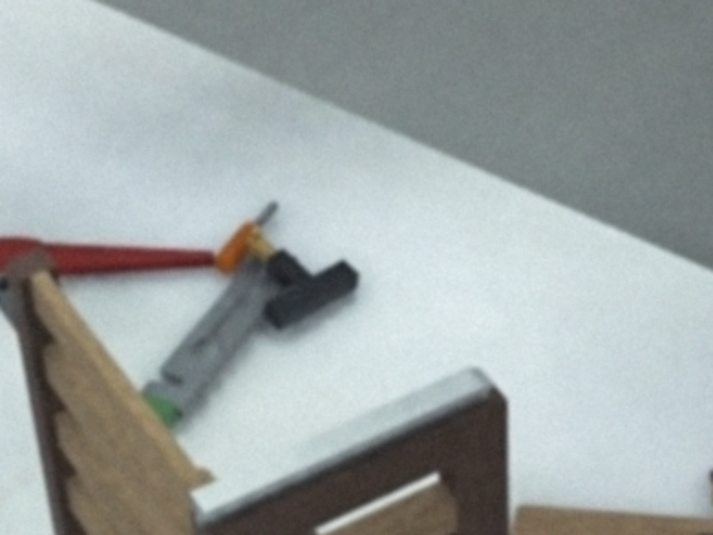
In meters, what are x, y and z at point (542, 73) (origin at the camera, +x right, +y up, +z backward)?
(0.174, 0.181, -2.497)

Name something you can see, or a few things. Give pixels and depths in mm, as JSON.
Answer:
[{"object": "wedge", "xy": [132, 256], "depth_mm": 1182}, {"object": "long flat bar", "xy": [202, 375], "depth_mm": 1124}]

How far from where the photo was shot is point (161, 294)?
3.849 ft

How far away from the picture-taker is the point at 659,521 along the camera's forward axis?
104.4 cm

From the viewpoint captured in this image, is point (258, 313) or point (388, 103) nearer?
point (258, 313)

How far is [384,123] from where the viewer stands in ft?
8.05

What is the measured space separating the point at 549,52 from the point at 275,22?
0.27m

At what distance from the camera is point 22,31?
132.2 centimetres

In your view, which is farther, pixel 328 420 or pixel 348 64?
pixel 348 64

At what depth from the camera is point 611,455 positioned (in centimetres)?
108.8

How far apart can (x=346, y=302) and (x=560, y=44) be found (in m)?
1.40

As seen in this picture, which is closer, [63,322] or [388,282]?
[63,322]

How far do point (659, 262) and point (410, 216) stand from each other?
11.5cm

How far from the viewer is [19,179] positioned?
1.24m

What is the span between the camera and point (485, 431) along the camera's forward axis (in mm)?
816

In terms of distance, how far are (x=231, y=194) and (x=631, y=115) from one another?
1.26 m

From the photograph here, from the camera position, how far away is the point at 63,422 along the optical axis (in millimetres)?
907

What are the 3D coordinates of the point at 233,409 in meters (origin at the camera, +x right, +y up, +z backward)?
(-0.052, -0.060, -1.118)
